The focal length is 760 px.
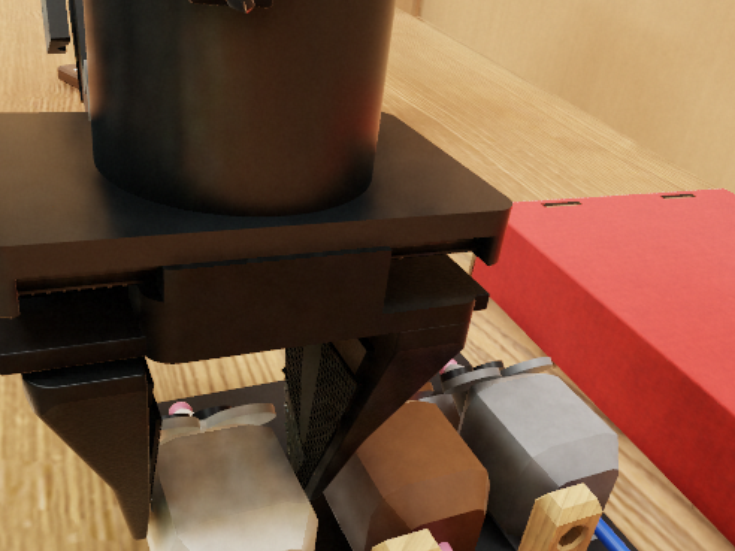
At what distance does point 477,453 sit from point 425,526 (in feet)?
0.17

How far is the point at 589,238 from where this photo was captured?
0.37 m

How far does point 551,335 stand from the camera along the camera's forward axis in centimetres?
34.9

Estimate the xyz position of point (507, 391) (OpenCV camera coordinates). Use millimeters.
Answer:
(47, 39, 250)

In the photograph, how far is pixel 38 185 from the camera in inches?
5.37

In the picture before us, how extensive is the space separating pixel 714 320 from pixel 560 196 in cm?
22.7

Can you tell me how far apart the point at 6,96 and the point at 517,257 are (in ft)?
1.32

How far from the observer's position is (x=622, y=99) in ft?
2.21

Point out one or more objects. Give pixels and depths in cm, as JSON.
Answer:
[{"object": "white mouse", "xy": [241, 499], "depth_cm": 18.8}, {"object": "brown mouse", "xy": [433, 477], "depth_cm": 21.1}]

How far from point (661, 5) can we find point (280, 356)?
1.577ft

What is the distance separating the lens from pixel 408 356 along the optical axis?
0.16 meters

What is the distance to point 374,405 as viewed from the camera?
175 millimetres

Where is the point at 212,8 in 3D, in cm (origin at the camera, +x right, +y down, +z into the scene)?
(-2.4, -4.1, 11.9)

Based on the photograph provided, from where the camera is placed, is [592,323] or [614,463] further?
[592,323]

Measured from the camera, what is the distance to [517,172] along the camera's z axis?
22.04 inches

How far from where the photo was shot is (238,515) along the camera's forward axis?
0.602ft
